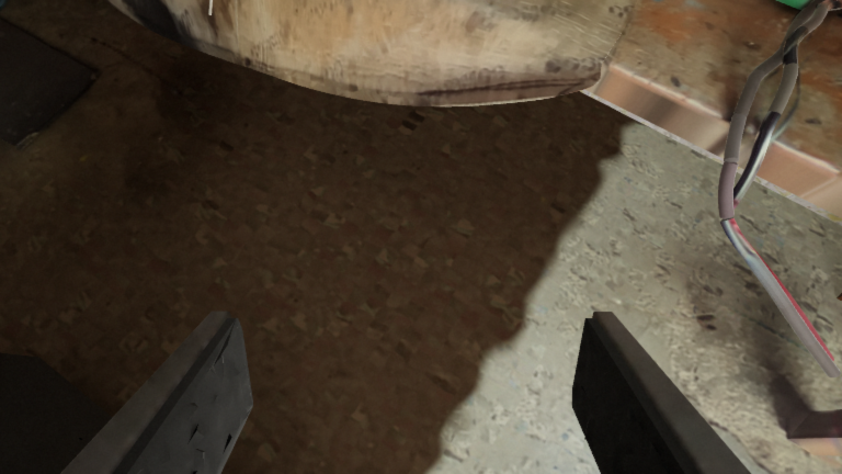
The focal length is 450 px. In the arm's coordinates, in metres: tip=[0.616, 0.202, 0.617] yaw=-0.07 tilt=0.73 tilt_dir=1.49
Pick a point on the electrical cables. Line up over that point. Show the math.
Electrical cables: at (799, 324)
Going straight down, the gripper lands at: (416, 393)
Gap right in the image ≈ 0.262 m
Gap up in the image ≈ 0.040 m
Image right, in the arm's axes = (cos(yaw), sin(yaw)) = (cos(-0.07), sin(-0.07)) = (0.998, -0.070)
Image up, in the arm's axes = (-sin(yaw), cos(yaw)) = (0.070, 0.998)
Move = gap right × image right + gap up × image up = 0.262 × (0.998, -0.070) + 0.040 × (0.070, 0.998) = (0.264, 0.022) m
Goal = tip + move = (0.616, 0.202) + (0.264, 0.022) = (0.880, 0.224) m
Length of the move = √(0.264² + 0.022²) = 0.265 m
Lined up before moving (within 0.02 m)? 0.265 ≥ 0.02, so no
